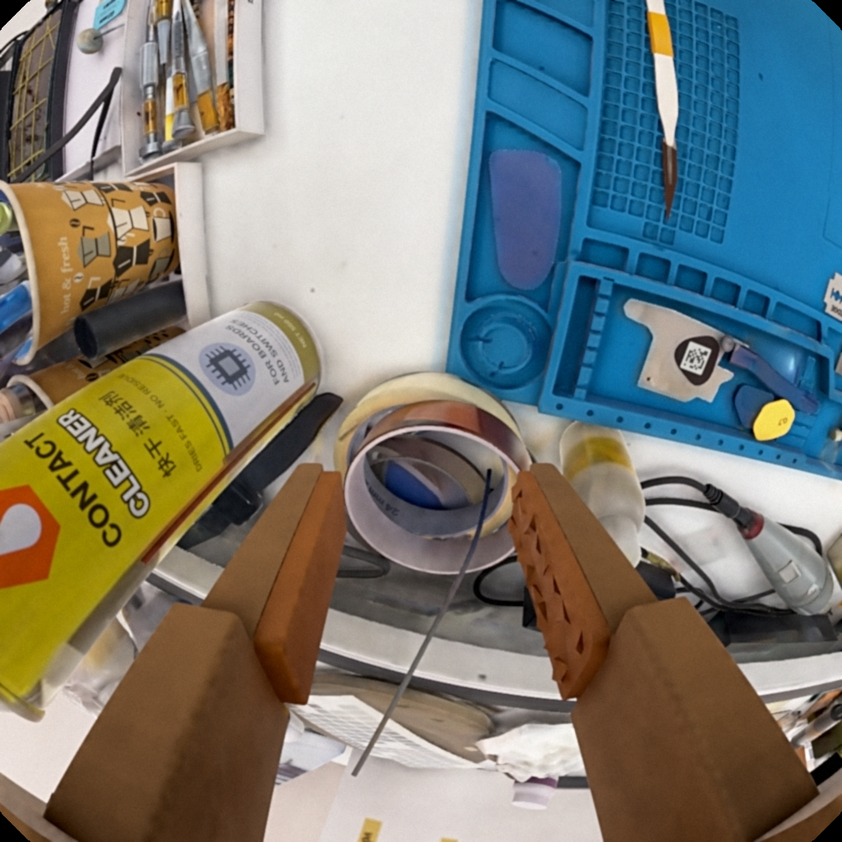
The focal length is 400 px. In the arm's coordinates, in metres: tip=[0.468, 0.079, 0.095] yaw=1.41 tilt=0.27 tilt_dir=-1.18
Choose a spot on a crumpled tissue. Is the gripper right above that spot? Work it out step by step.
Crumpled tissue: at (521, 756)
Going straight down, the gripper lands at: (484, 317)
Gap right in the image ≈ 0.050 m
Gap up in the image ≈ -0.172 m
Image right, in the arm's axes = (cos(yaw), sin(yaw)) = (cos(1.41), sin(1.41)) = (0.160, 0.987)
Image up, in the arm's axes = (-sin(yaw), cos(yaw)) = (-0.987, 0.160)
Move = gap right * image right + gap up * image up = 0.050 * (0.160, 0.987) + (-0.172) * (-0.987, 0.160) = (0.178, 0.022) m
Target = tip + move = (0.468, 0.079) + (0.178, 0.022) = (0.646, 0.101) m
Distance to move = sqrt(0.178^2 + 0.022^2) = 0.179 m
Lined up (within 0.02 m)? 0.179 >= 0.02, so no
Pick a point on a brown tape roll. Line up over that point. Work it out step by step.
Brown tape roll: at (410, 446)
Going straight down, the gripper lands at: (484, 317)
Gap right in the image ≈ -0.032 m
Gap up in the image ≈ -0.069 m
Image right, in the arm's axes = (cos(yaw), sin(yaw)) = (cos(1.41), sin(1.41)) = (0.160, 0.987)
Image up, in the arm's axes = (-sin(yaw), cos(yaw)) = (-0.987, 0.160)
Move = gap right * image right + gap up * image up = -0.032 * (0.160, 0.987) + (-0.069) * (-0.987, 0.160) = (0.063, -0.043) m
Target = tip + move = (0.468, 0.079) + (0.063, -0.043) = (0.531, 0.036) m
Distance to move = sqrt(0.063^2 + (-0.043)^2) = 0.076 m
Already lined up (within 0.02 m)? 0.076 >= 0.02, so no
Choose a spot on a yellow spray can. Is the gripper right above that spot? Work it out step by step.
Yellow spray can: at (182, 399)
Going straight down, the gripper lands at: (484, 317)
Gap right in the image ≈ -0.090 m
Gap up in the image ≈ -0.007 m
Image right, in the arm's axes = (cos(yaw), sin(yaw)) = (cos(1.41), sin(1.41)) = (0.160, 0.987)
Image up, in the arm's axes = (-sin(yaw), cos(yaw)) = (-0.987, 0.160)
Move = gap right * image right + gap up * image up = -0.090 * (0.160, 0.987) + (-0.007) * (-0.987, 0.160) = (-0.007, -0.090) m
Target = tip + move = (0.468, 0.079) + (-0.007, -0.090) = (0.461, -0.011) m
Distance to move = sqrt((-0.007)^2 + (-0.090)^2) = 0.090 m
Lined up (within 0.02 m)? 0.090 >= 0.02, so no
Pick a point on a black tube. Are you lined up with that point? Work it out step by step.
Black tube: at (130, 325)
Going straight down, the gripper lands at: (484, 317)
Gap right in the image ≈ -0.155 m
Gap up in the image ≈ 0.010 m (measured parallel to the ground, though from here the point appears below the landing spot)
Image right, in the arm's axes = (cos(yaw), sin(yaw)) = (cos(1.41), sin(1.41)) = (0.160, 0.987)
Image up, in the arm's axes = (-sin(yaw), cos(yaw)) = (-0.987, 0.160)
Move = gap right * image right + gap up * image up = -0.155 * (0.160, 0.987) + 0.010 * (-0.987, 0.160) = (-0.035, -0.151) m
Target = tip + move = (0.468, 0.079) + (-0.035, -0.151) = (0.433, -0.072) m
Distance to move = sqrt((-0.035)^2 + (-0.151)^2) = 0.155 m
Lined up (within 0.02 m)? 0.155 >= 0.02, so no
